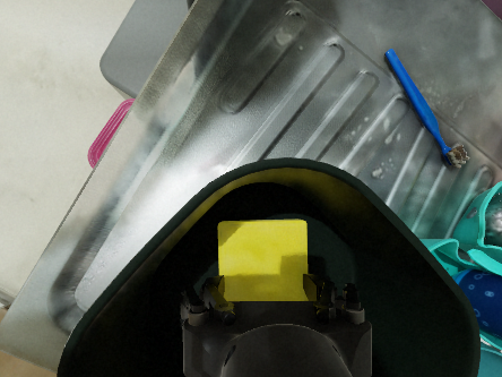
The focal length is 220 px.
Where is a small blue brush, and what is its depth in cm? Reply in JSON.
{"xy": [408, 85], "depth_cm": 24.1}
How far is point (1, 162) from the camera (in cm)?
92.9
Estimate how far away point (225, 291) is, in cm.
20.7
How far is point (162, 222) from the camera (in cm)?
22.8
